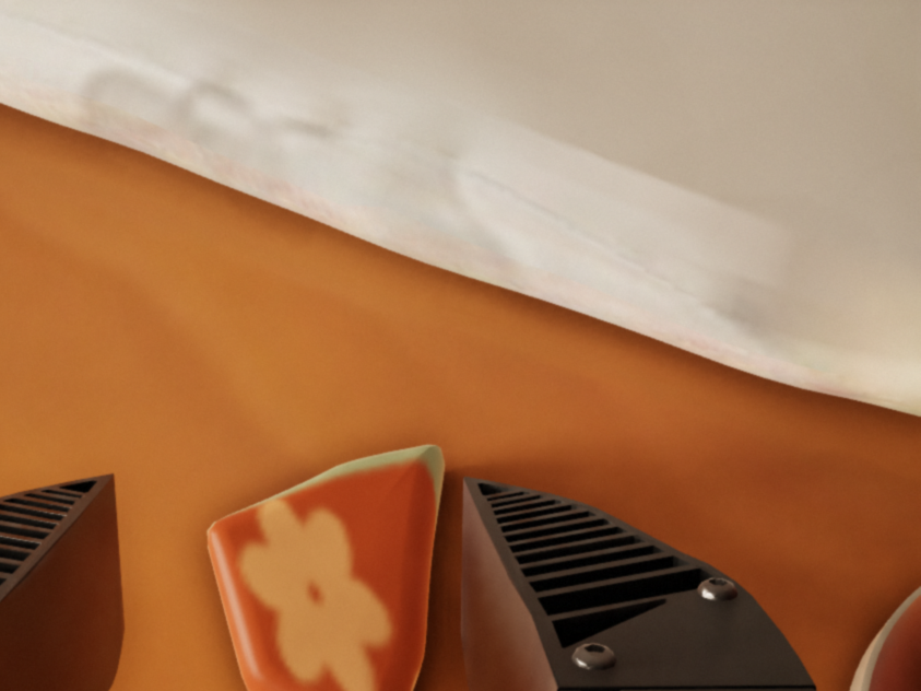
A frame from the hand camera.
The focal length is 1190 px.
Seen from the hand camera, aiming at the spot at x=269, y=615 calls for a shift down.
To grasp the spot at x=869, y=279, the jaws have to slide right.
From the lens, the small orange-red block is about 7 inches away.
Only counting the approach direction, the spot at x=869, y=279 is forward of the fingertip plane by 2 inches.
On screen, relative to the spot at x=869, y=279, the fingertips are lower.
